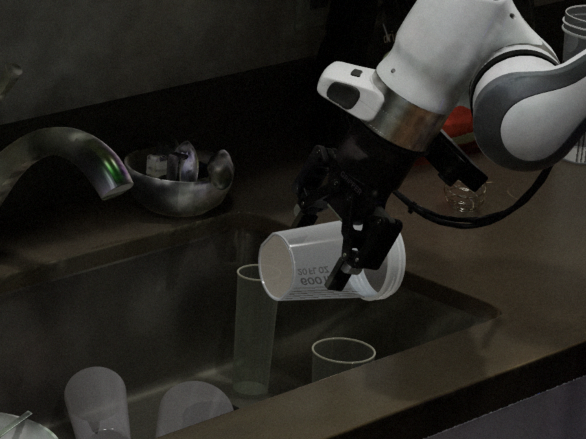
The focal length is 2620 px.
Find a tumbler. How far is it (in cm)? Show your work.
Position in the image: (253, 366)
Endpoints: (234, 330), (274, 332)
Apparent span = √((274 - 234)² + (332 - 330)²) = 40 px
Physical span ≈ 4.4 cm
Depth = focal length · physical span / apparent span = 2620 · 4.4 / 40 = 288.2 cm
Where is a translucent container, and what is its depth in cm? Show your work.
Position in the image: (97, 397)
Endpoints: (70, 420), (127, 403)
Apparent span = √((127 - 70)² + (420 - 403)²) = 59 px
Physical span ≈ 6.5 cm
Depth = focal length · physical span / apparent span = 2620 · 6.5 / 59 = 288.6 cm
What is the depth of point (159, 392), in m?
2.966
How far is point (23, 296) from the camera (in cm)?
277.0
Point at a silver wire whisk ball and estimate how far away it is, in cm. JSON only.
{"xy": [477, 196], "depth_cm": 303.4}
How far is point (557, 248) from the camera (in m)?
2.970
